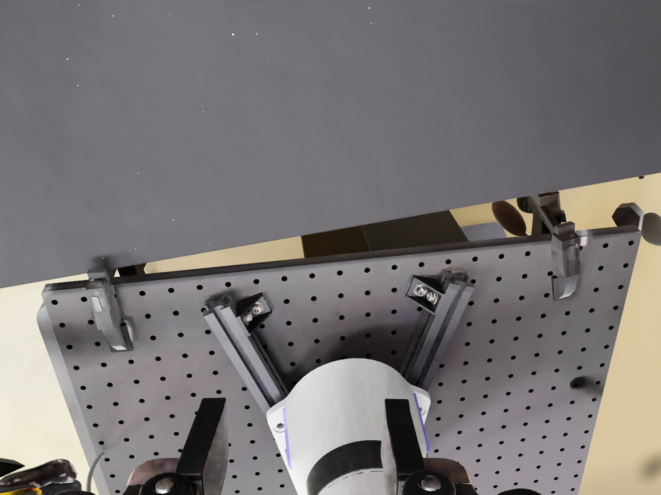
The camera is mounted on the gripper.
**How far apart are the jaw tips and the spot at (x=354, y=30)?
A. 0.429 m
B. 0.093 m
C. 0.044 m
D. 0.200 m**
A

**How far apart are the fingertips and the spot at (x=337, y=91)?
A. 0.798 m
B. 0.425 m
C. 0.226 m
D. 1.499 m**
B

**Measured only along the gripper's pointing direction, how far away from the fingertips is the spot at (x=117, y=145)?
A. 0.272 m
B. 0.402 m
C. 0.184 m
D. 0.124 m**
B

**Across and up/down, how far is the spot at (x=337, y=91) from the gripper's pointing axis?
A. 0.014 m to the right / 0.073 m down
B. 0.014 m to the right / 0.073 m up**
B

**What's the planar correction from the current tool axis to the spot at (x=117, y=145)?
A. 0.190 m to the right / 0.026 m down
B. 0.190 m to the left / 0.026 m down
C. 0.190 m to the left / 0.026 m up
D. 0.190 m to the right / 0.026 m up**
C

